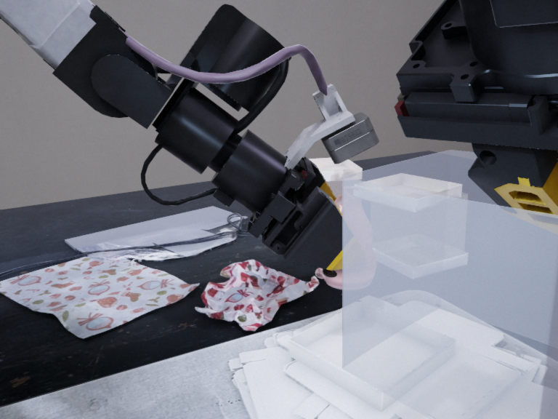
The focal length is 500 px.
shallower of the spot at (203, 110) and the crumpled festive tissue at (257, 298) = The spot at (203, 110)
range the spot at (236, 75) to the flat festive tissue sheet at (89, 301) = 394mm
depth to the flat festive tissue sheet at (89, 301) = 612mm
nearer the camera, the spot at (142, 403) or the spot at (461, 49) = The spot at (461, 49)
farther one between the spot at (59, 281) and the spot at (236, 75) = The spot at (59, 281)
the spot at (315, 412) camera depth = 372mm
